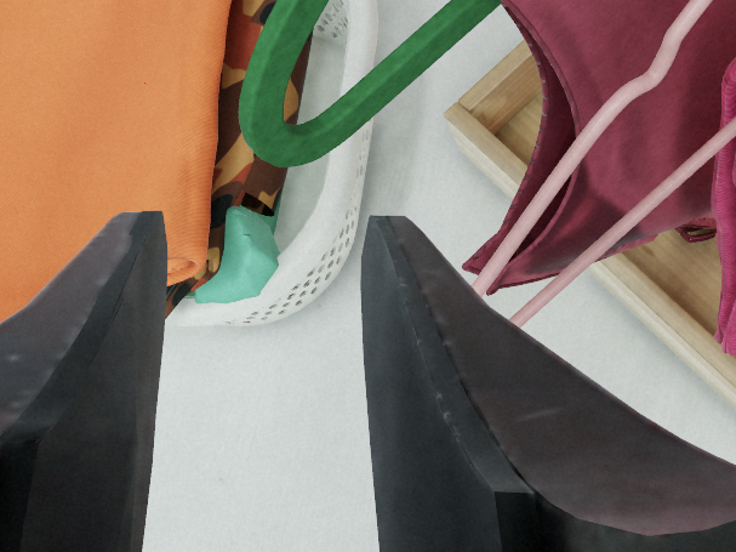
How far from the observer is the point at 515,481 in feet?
0.245

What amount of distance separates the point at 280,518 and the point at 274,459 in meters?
0.034

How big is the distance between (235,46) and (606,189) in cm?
28.0

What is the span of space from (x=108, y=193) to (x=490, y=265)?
367 millimetres

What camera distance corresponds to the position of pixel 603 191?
399 millimetres

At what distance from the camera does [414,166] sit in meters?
0.712

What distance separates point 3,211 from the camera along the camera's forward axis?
61.8 cm

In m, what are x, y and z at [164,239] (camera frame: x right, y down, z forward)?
(-0.026, -0.005, 0.149)

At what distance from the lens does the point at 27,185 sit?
616 mm

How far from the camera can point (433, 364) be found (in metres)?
0.098

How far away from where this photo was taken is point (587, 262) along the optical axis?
289 mm

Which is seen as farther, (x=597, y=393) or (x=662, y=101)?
(x=662, y=101)

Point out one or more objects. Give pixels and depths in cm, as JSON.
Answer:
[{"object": "green cloth", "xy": [243, 250], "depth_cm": 59.4}, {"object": "green hanger", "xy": [332, 127], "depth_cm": 29.3}]

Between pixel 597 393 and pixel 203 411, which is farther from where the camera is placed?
pixel 203 411

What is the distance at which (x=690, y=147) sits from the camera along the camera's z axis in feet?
1.345

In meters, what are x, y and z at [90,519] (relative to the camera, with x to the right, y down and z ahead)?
(-0.021, 0.018, 0.088)

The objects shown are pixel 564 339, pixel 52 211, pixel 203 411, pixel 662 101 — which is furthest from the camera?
pixel 203 411
